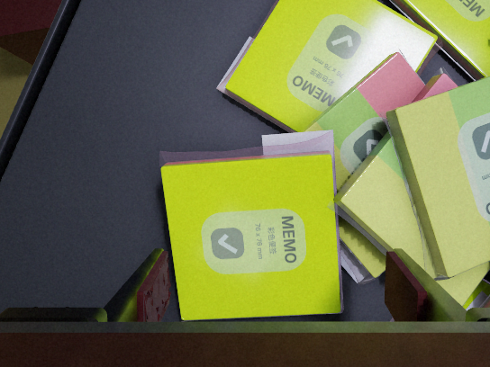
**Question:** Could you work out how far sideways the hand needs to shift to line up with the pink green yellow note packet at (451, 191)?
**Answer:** right 0.076 metres

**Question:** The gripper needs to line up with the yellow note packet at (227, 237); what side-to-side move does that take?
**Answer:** left 0.023 metres

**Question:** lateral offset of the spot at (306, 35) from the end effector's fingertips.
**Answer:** right 0.016 metres

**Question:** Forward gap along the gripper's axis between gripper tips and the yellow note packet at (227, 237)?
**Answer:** 0.039 metres

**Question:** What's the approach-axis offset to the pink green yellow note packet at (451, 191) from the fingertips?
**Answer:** 0.027 metres

